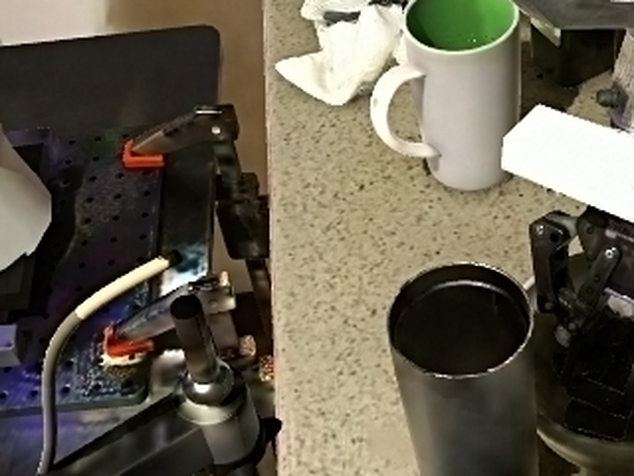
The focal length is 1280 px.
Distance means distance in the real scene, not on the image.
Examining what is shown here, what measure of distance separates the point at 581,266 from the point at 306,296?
0.714 feet

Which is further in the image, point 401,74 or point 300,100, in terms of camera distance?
point 300,100

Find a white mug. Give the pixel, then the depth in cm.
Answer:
[440, 70], 91.0 cm

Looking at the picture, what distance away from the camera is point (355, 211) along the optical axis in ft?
3.328

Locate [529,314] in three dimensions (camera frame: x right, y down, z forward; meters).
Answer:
(0.116, 0.041, 0.691)

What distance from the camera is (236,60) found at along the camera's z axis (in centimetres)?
162.9

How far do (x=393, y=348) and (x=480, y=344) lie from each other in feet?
0.322

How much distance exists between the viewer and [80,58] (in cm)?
128.6

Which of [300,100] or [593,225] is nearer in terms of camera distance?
[593,225]

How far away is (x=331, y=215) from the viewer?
1.015m

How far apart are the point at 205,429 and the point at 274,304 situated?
0.544 meters

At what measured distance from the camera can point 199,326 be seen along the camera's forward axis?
1.312ft

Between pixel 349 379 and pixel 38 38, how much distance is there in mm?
849

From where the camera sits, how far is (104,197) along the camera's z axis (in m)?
1.136

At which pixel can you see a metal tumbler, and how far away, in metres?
(488, 373), 0.662 metres

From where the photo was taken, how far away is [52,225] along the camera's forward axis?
3.683 ft

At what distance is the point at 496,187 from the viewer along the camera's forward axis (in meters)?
1.009

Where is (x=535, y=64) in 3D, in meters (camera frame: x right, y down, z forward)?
(0.188, -0.148, 1.094)
